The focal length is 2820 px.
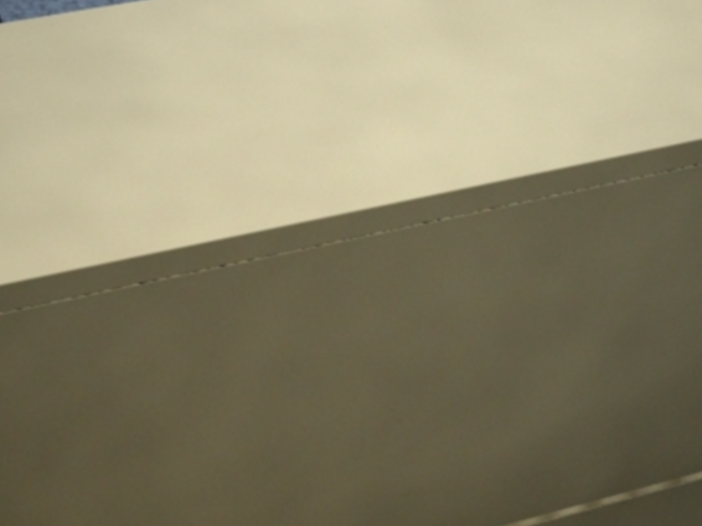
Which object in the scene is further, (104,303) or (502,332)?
(502,332)

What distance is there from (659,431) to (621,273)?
7.3 cm

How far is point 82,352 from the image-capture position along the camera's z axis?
723 mm

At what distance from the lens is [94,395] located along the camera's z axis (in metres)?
0.734

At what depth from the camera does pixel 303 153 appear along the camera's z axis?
75.9 cm

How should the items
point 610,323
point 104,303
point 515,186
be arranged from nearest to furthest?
point 104,303
point 515,186
point 610,323

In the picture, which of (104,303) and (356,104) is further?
(356,104)

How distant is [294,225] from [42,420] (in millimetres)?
82

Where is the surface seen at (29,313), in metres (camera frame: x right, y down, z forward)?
(-0.080, 0.013, 0.707)

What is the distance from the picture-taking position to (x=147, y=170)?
0.744 metres

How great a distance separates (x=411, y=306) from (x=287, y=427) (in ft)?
0.157

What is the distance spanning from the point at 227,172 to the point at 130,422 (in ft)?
0.233

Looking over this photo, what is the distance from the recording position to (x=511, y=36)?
821 mm

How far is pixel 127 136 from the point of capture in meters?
0.756

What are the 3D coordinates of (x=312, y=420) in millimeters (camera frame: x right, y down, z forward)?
(-11, 43, 780)

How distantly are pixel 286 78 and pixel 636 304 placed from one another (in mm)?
123

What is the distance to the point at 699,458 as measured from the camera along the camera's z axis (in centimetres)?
87.6

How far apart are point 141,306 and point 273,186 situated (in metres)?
0.050

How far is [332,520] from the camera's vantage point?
0.809 metres

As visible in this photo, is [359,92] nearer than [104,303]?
No

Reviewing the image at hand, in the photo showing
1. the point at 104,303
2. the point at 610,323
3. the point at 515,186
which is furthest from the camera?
the point at 610,323

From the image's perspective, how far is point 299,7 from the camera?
81.9 centimetres

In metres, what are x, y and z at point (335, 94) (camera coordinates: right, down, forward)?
(-0.004, -0.047, 0.785)
